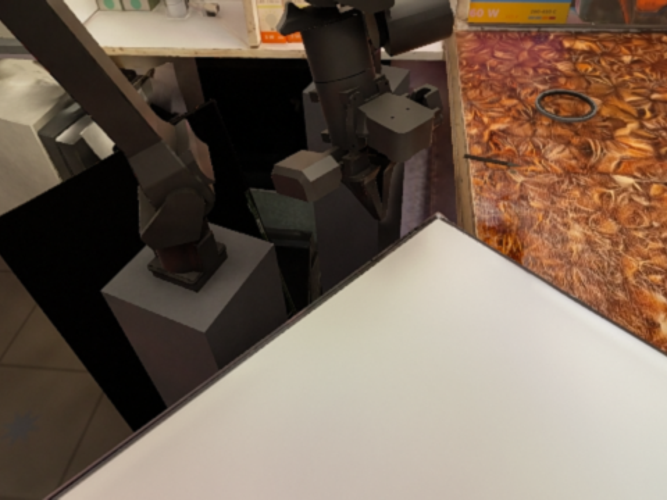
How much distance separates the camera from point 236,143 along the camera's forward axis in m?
1.50

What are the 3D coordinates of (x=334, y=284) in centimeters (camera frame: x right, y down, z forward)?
(0.2, 7.8, 119.9)

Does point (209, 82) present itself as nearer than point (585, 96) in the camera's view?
No

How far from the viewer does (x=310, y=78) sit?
1330 mm

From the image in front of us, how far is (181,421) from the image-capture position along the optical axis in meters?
0.41

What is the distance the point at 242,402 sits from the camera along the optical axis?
0.41 metres

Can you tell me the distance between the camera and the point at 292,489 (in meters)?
0.36

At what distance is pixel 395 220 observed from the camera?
3.658 ft

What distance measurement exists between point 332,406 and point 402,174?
0.72 m

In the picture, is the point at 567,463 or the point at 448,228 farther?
the point at 448,228

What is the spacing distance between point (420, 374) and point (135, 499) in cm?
22.8

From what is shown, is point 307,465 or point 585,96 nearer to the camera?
point 307,465

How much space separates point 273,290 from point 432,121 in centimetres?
31.0

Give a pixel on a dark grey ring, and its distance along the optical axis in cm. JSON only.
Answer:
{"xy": [559, 92], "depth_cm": 82.2}

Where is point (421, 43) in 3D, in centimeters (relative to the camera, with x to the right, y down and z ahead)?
(7.9, -18.5, 46.4)

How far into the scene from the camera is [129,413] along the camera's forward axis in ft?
3.94

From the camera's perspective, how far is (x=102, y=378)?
112.8 centimetres

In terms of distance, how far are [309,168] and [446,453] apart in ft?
0.83
